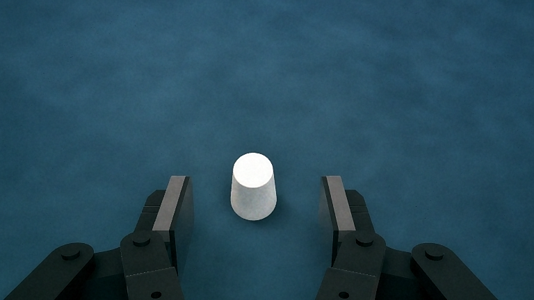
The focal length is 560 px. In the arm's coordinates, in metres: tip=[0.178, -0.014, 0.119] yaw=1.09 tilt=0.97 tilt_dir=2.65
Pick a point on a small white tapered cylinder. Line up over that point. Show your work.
Small white tapered cylinder: pixel (247, 191)
Spot straight below the gripper: (256, 240)
Error right in the image ≈ -0.004 m
Error up in the image ≈ 0.010 m
Image right, in the arm's axes = (cos(yaw), sin(yaw)) = (cos(1.09), sin(1.09)) = (0.462, 0.887)
Image up, in the arm's axes = (-sin(yaw), cos(yaw)) = (-0.887, 0.462)
Move = error right · image right + error up · image up = -0.004 · (0.462, 0.887) + 0.010 · (-0.887, 0.462) = (-0.011, 0.001) m
Goal = tip + move = (0.178, -0.014) + (-0.011, 0.001) = (0.167, -0.013) m
Length of the move = √((-0.011)² + 0.001²) = 0.011 m
Lined up before the move (within 0.02 m)? 0.011 < 0.02, so yes
